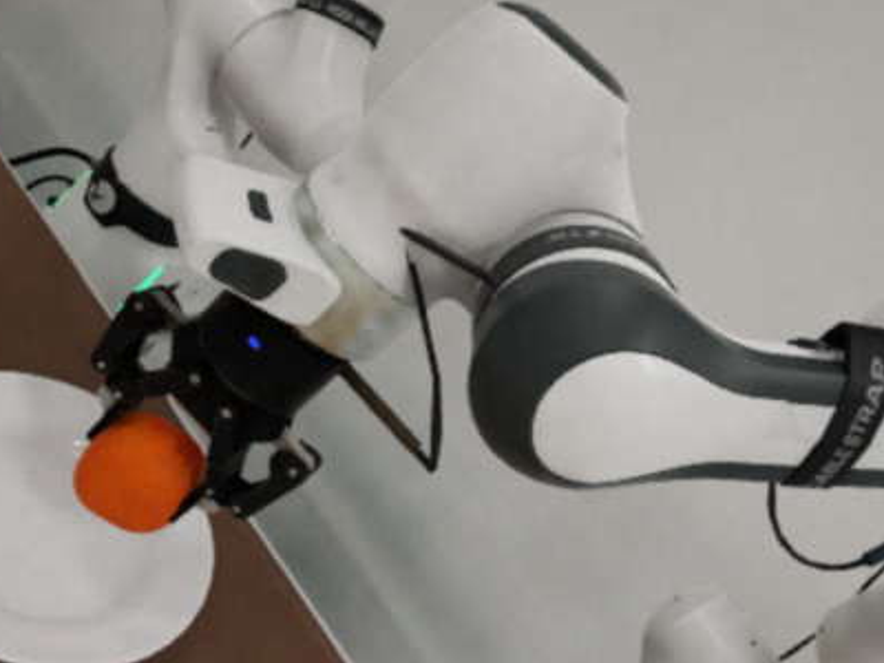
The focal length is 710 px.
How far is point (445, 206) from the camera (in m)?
0.309
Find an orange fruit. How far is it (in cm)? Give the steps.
Position in the image: (142, 496)
Edges: (101, 518), (174, 426)
Span in the image = √((174 - 101)² + (518 - 426)²) = 117 px
True span ≈ 7.0 cm
Distance = focal length × true span / span in the image = 710 × 7.0 / 117 = 42.5 cm
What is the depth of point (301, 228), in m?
0.329
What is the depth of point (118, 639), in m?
0.451
